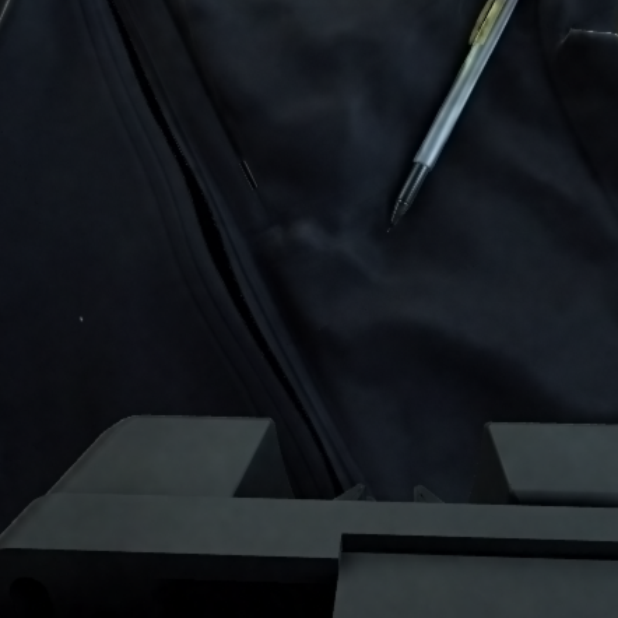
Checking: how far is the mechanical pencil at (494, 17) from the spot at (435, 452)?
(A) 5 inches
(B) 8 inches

B

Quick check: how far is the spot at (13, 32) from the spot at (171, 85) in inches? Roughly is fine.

3 inches.

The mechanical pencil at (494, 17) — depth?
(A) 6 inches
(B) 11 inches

A

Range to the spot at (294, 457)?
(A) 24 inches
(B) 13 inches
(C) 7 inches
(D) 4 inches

C

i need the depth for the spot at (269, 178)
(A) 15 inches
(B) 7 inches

B

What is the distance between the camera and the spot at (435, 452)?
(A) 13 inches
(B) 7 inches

B

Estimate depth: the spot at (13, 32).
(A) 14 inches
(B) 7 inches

B

